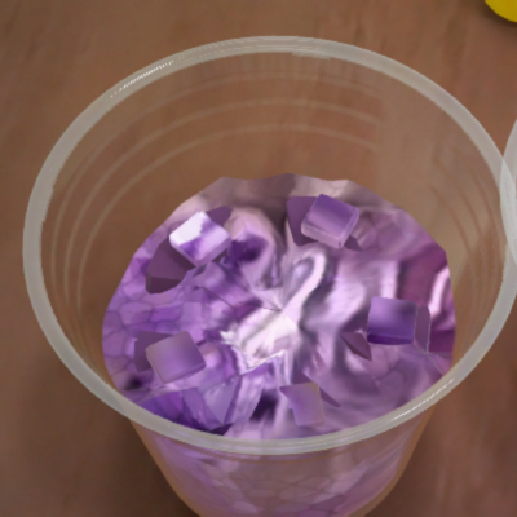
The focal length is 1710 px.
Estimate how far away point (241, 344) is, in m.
0.368
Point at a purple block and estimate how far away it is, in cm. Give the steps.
Pixel: (198, 238)
Edge pixels: (184, 223), (217, 255)
Apparent size = √((217 − 184)² + (255 − 223)²) = 46 px
Actual size ≈ 1.0 cm
Distance = focal length × actual size / apparent size = 1710 × 1.0 / 46 = 37.2 cm
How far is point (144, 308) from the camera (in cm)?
37.4
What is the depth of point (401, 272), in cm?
37.2
